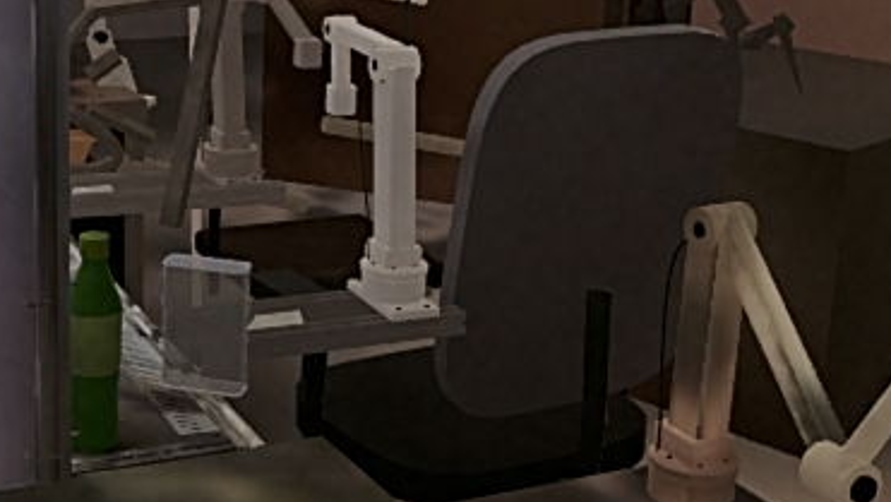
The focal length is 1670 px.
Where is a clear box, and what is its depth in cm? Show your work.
Pixel: (202, 318)
Opposite edges: (200, 393), (205, 257)
Size in the image = sqrt((205 - 200)**2 + (393 - 257)**2) = 136 px
Actual size ~ 15.8 cm
Distance = focal length * actual size / size in the image = 1670 * 15.8 / 136 = 194.0 cm
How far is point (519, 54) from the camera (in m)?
2.126
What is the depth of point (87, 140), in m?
3.164
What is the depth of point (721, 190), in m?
2.396
